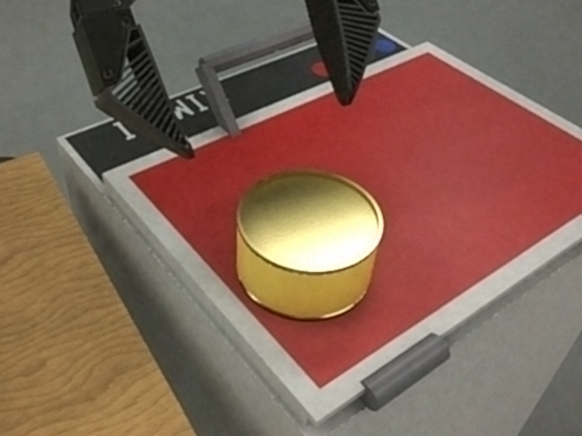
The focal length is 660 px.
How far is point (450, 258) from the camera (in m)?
0.376
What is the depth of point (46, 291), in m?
0.369
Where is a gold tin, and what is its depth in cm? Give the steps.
Pixel: (281, 222)
Opposite edges: (308, 322), (310, 169)
Size in pixels = sqrt((310 - 308)^2 + (322 - 169)^2) = 153 px
Actual size: about 8.5 cm
Depth = focal length * actual size / size in pixels = 660 * 8.5 / 153 = 36.7 cm
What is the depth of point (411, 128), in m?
0.464
